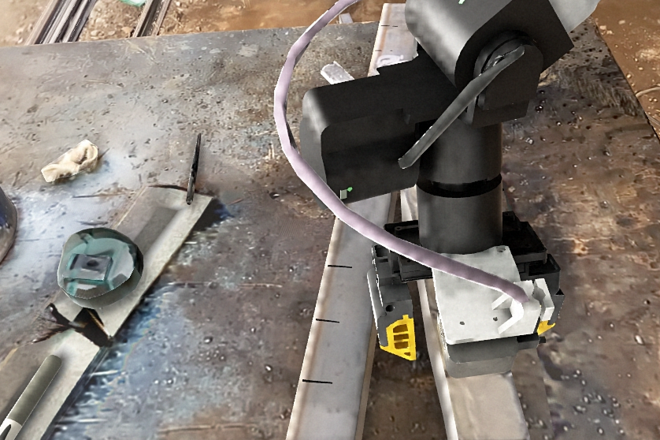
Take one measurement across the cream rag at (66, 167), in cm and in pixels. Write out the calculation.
Actual size: about 6.4 cm
Edges: (47, 181), (97, 147)
Size in pixels = sqrt((97 - 47)^2 + (181 - 147)^2) = 60 px
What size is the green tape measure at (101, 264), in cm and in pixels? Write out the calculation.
Actual size: about 7.7 cm
Edges: (91, 308), (110, 228)
Size in pixels = sqrt((110 - 91)^2 + (308 - 228)^2) = 82 px
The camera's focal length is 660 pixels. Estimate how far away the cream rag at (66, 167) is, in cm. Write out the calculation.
Distance = focal length * actual size / size in pixels = 660 * 6.4 / 60 = 70.4 cm
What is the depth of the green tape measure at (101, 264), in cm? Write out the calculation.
Distance = focal length * actual size / size in pixels = 660 * 7.7 / 82 = 62.0 cm
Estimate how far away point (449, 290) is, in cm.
40.2
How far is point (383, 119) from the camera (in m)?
0.371
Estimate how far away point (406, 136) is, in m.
0.385
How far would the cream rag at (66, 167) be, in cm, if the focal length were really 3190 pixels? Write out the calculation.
Distance = focal length * actual size / size in pixels = 3190 * 6.4 / 60 = 340.3 cm
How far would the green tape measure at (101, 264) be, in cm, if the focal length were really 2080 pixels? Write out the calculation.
Distance = focal length * actual size / size in pixels = 2080 * 7.7 / 82 = 195.3 cm
